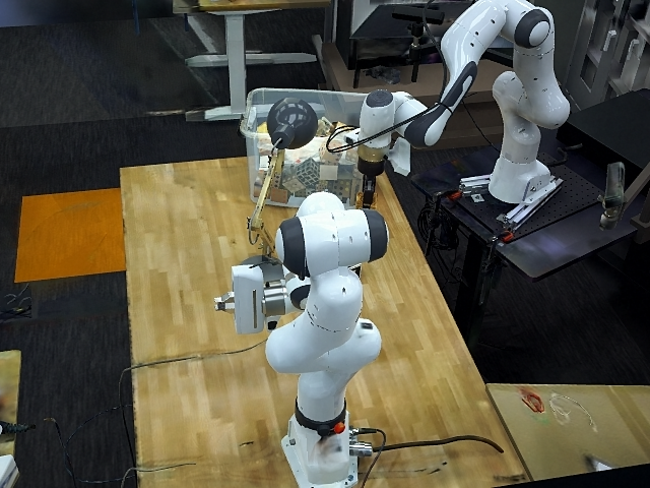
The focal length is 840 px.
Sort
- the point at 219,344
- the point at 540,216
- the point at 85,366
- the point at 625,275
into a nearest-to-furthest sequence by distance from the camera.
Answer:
the point at 219,344 → the point at 540,216 → the point at 85,366 → the point at 625,275

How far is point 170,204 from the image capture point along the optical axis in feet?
9.068

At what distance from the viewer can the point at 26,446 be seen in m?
2.882

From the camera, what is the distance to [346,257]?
5.207 feet

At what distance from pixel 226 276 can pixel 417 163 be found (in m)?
2.012

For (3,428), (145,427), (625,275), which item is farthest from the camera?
(625,275)

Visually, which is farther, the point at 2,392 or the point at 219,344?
the point at 219,344

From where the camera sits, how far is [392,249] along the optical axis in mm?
2633

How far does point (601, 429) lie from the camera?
2.109 metres

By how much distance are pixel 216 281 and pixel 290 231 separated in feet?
3.170

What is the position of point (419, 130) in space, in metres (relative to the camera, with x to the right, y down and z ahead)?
(0.241, -0.288, 2.153)

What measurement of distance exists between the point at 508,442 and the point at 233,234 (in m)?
1.072

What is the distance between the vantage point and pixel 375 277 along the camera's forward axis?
99.68 inches

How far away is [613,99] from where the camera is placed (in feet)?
10.279

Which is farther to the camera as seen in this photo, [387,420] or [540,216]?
[540,216]

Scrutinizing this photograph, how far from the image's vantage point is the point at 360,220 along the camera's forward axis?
5.222 feet

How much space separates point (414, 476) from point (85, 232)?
2276 millimetres

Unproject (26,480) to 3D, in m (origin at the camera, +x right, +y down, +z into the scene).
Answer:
(-0.991, 0.785, 2.781)

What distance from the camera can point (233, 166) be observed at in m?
2.947

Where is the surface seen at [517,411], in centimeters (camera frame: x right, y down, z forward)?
(48.5, 42.1, 213.9)

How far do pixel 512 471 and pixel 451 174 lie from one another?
1.175m

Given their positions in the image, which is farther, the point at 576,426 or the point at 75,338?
the point at 75,338

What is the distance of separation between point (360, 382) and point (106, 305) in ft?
5.142
